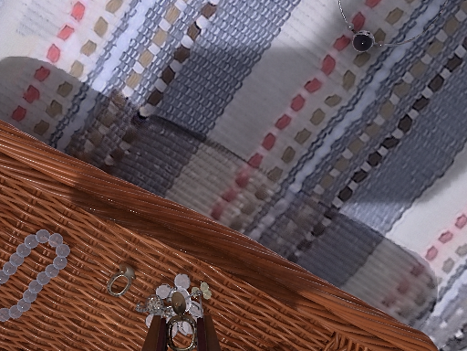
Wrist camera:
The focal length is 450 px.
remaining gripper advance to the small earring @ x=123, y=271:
2.3 in
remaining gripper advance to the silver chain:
1.5 in
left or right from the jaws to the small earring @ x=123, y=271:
left
